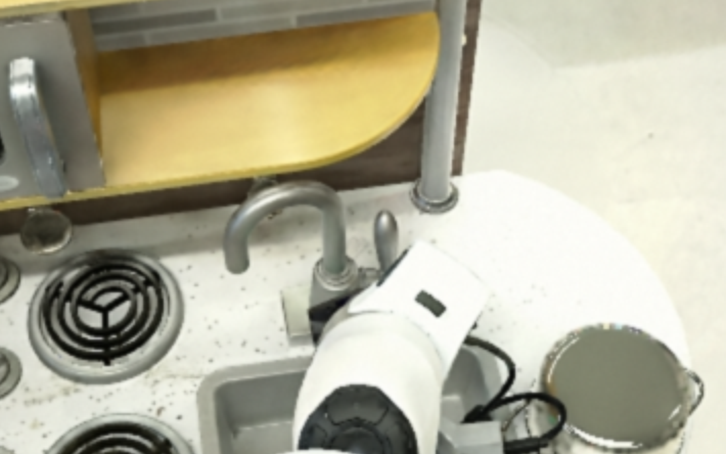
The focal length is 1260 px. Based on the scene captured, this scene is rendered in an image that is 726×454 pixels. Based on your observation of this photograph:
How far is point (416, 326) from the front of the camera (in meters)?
0.822

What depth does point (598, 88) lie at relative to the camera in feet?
6.647

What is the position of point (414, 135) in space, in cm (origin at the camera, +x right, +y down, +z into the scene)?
(4.6, -8.2, 113.6)

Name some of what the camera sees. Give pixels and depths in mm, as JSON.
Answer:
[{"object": "tap spout", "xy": [252, 207], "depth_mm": 936}, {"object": "silver pot", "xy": [606, 424], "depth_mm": 973}]

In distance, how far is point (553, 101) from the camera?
6.594 ft

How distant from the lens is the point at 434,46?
3.139 ft

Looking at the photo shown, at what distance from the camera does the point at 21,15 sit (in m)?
0.737

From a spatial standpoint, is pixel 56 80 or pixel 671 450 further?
pixel 671 450

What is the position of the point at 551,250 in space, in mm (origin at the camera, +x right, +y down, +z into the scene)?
(169, 21, 1146)

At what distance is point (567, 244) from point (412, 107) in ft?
0.957

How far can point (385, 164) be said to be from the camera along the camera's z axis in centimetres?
116.2

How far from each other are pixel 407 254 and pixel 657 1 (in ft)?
4.760

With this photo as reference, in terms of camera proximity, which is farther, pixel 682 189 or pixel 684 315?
pixel 682 189

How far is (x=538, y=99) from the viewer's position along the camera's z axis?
2.012m

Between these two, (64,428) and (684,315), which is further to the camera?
(684,315)

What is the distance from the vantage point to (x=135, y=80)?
3.064ft

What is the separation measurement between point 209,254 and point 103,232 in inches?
4.04

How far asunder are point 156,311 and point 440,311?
342 millimetres
